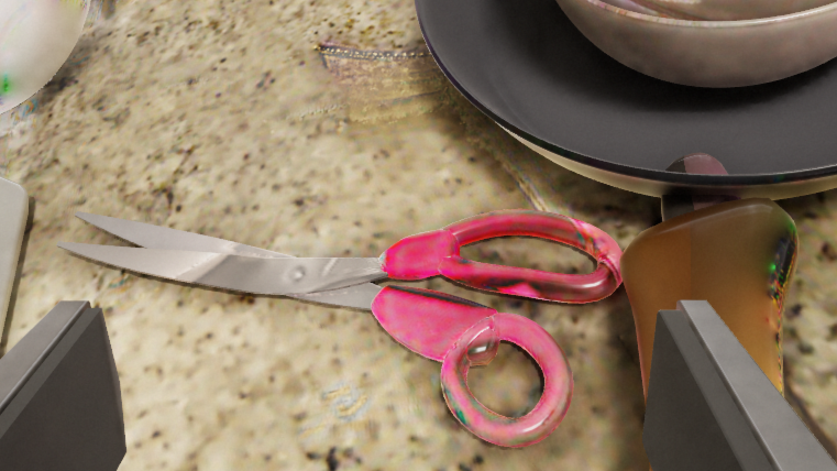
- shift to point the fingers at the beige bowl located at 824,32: 127 mm right, 23 mm up.
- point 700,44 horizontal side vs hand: Right.
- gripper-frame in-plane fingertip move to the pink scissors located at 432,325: 7 mm right, 72 mm down.
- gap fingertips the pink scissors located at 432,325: 155 mm.
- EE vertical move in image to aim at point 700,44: Up.
